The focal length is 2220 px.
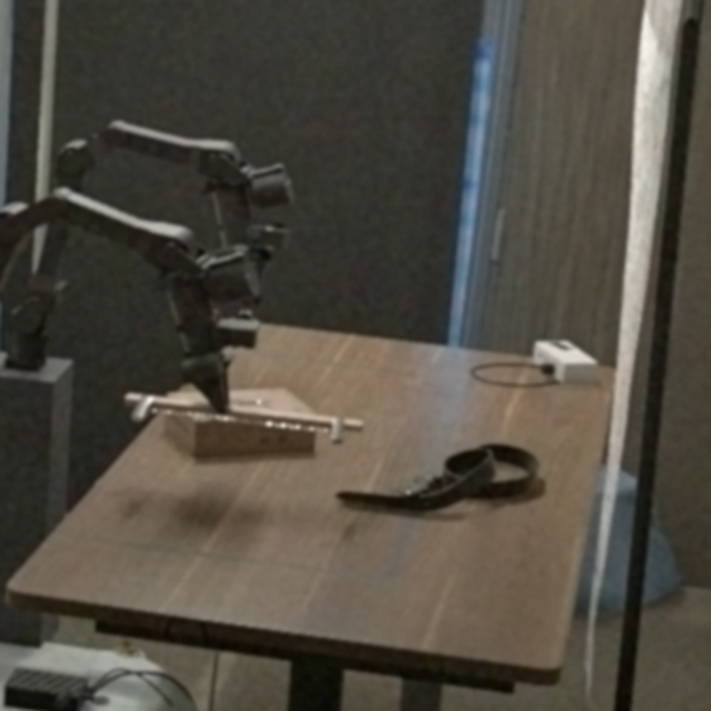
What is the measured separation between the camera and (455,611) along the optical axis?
2.94 meters

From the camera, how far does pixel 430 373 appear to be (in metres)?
4.04

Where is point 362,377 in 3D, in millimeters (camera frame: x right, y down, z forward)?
(12, 39, 3983)

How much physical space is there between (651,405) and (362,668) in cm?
49.9

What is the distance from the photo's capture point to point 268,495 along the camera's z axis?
10.914ft

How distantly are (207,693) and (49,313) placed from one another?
1.19m

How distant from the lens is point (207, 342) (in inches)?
127.65

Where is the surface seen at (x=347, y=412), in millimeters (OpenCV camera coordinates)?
(-14, 96, 3769)

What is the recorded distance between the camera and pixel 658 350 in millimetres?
2804

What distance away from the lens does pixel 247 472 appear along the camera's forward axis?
11.227ft

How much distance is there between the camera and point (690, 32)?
8.850 ft

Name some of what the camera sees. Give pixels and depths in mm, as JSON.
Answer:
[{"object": "black belt", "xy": [432, 502], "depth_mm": 3301}, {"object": "light wooden bar", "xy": [337, 432], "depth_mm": 3216}]

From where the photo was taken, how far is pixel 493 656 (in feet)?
9.22
